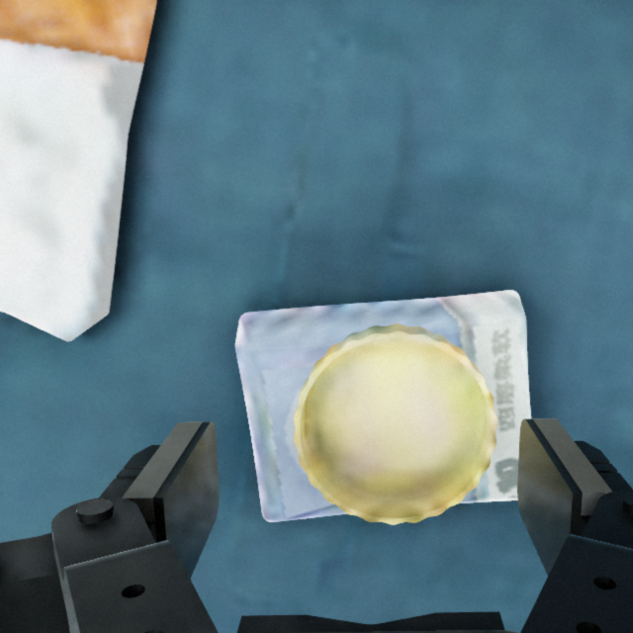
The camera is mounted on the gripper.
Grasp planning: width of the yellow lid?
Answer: 48 mm
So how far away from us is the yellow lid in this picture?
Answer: 173 mm
